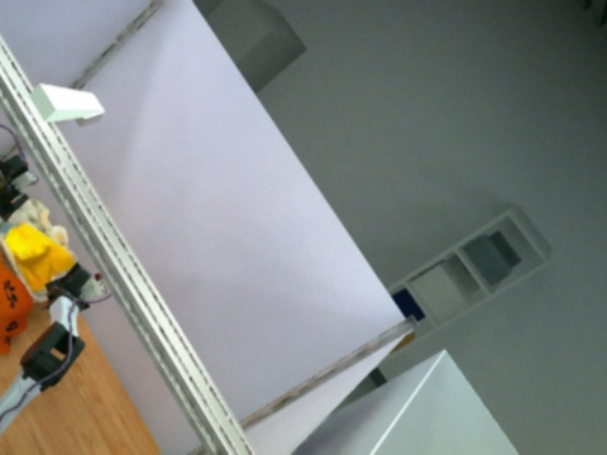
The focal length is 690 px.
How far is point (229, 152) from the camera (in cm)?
208.0
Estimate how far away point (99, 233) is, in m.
0.967
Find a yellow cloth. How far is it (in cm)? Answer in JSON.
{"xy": [51, 255], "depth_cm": 217.5}
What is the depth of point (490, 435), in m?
1.785
